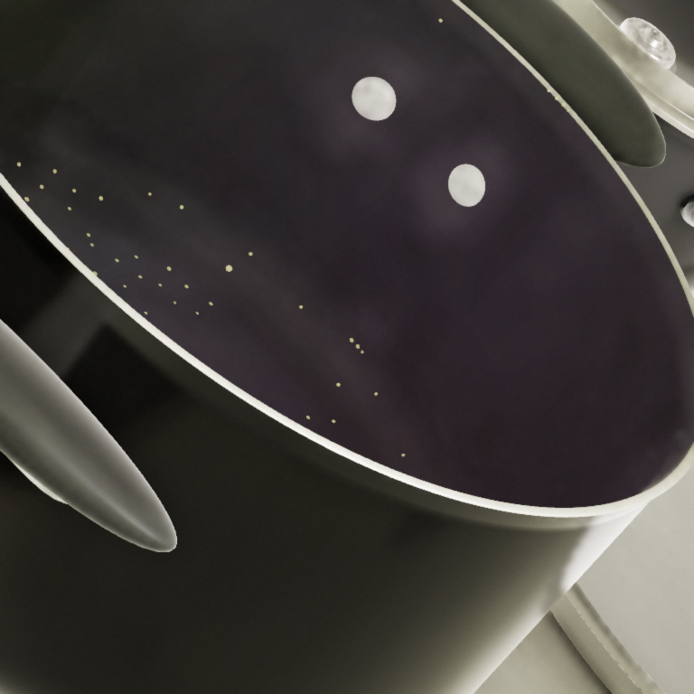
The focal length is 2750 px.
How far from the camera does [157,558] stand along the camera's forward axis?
1.830 ft

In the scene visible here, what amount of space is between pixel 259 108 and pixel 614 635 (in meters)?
0.17

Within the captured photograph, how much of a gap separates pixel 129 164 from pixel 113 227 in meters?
0.02

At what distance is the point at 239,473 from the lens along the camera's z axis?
54.5 cm

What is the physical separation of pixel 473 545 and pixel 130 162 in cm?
22.9

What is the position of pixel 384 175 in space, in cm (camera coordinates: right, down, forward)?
(1.0, -4.7, 74.8)

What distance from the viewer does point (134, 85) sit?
0.75m

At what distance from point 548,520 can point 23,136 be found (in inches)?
9.32

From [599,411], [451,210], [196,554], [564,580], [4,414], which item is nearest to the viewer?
[4,414]

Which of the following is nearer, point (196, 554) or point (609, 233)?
point (196, 554)

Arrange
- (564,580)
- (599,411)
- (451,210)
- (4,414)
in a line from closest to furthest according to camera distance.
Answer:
(4,414)
(564,580)
(599,411)
(451,210)

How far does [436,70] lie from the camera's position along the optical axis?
2.399 ft

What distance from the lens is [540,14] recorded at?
755mm

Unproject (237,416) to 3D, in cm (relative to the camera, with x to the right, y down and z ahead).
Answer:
(-2.1, 1.4, 53.7)

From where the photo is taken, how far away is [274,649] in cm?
57.6

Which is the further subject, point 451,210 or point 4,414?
point 451,210

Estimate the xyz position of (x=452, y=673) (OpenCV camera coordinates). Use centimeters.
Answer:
(2.4, 7.3, 61.3)

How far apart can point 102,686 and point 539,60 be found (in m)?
0.25

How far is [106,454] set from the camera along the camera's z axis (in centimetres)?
49.8

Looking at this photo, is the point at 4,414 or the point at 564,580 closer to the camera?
the point at 4,414

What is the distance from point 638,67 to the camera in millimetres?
860

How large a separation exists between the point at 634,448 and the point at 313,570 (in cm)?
13.2

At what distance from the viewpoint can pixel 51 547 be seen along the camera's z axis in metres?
0.56
